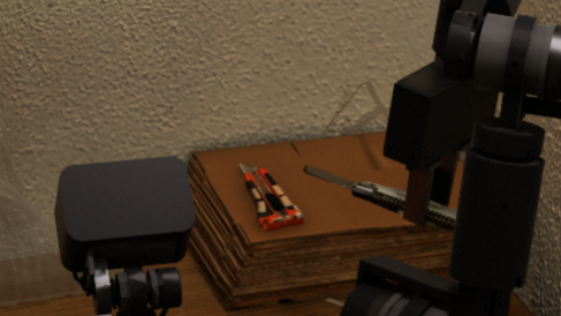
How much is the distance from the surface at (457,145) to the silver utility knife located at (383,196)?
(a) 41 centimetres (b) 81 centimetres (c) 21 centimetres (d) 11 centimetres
(d) 11 centimetres
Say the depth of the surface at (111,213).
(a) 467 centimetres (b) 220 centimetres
(b) 220 centimetres
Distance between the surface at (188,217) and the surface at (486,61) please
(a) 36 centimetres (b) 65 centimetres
(a) 36 centimetres
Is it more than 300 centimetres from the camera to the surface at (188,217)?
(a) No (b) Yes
(a) No
